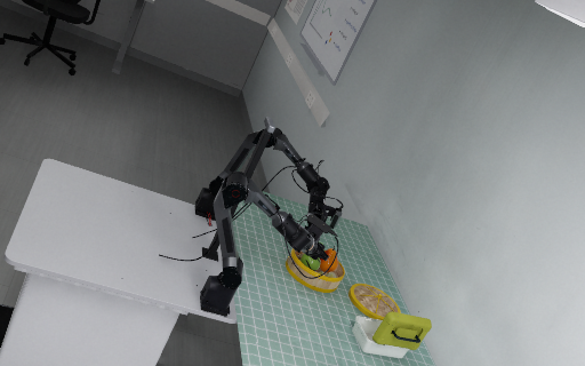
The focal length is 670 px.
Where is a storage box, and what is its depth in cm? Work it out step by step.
Position in the image: (410, 333)
Edge pixels: (353, 327), (423, 339)
Apparent size = √((423 - 353)² + (339 - 327)²) = 71 px
Physical size ≈ 23.9 cm
Depth = focal length · physical size / apparent size = 670 · 23.9 / 71 = 225.5 cm
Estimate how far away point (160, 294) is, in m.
2.017
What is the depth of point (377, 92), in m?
3.651
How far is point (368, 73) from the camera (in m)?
3.859
